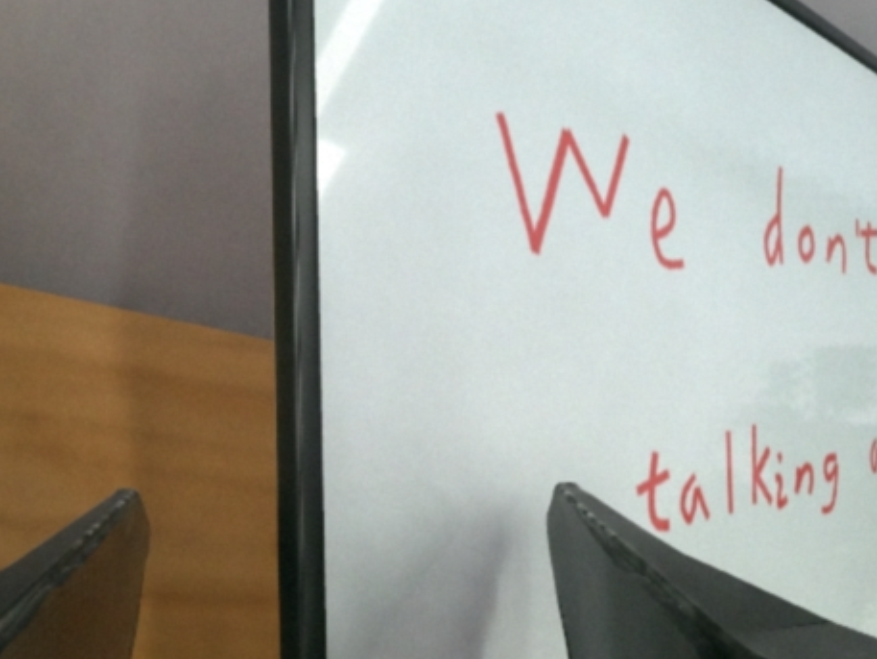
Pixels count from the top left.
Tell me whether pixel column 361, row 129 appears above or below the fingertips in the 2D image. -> Above.
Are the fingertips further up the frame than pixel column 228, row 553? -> Yes.
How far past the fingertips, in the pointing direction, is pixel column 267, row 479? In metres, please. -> Approx. 0.098 m.
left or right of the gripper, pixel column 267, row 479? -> Left.
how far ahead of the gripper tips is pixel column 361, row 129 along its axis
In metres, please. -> Approx. 0.040 m.
